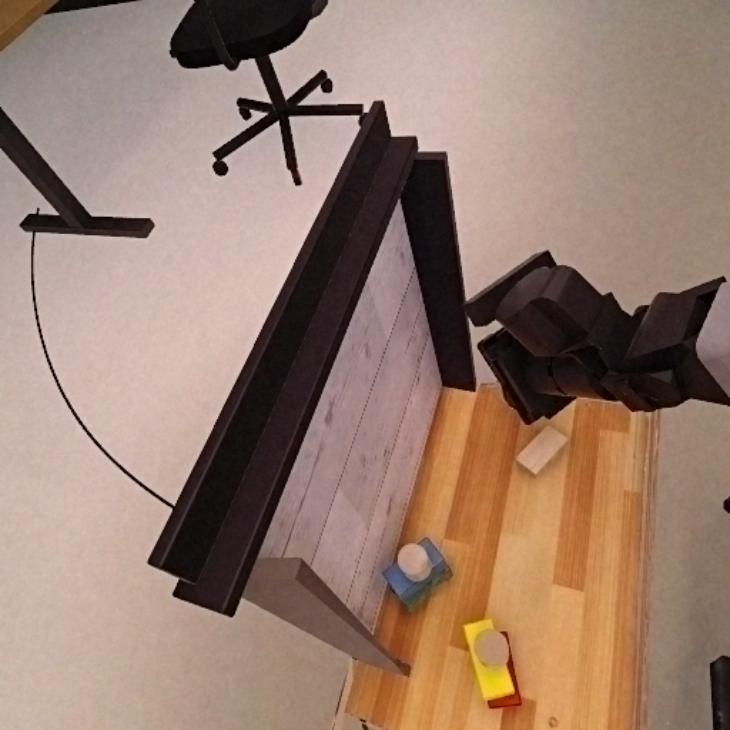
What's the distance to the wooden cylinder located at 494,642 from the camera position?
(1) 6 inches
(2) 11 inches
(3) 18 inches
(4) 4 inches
(3) 18 inches

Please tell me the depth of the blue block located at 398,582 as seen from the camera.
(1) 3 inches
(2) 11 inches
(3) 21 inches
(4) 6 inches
(3) 21 inches

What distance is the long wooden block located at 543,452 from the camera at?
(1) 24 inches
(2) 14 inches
(1) 24 inches

